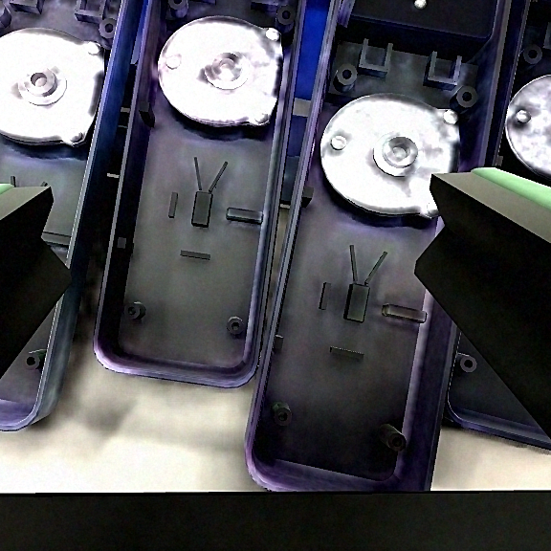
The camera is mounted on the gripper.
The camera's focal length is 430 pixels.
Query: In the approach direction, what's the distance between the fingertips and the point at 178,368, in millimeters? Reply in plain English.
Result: For the fingertips to be even with the point at 178,368, the arm must advance 38 millimeters.
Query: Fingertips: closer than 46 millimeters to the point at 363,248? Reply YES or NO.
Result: NO
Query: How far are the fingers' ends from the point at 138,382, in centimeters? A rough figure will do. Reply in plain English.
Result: The gap between the jaw tips and the point at 138,382 is about 10 centimeters.
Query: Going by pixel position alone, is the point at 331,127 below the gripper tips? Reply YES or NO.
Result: NO.
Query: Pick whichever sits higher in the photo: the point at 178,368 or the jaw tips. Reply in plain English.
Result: In the photo, the jaw tips appear higher than the point at 178,368.
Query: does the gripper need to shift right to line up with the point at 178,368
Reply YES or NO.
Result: NO
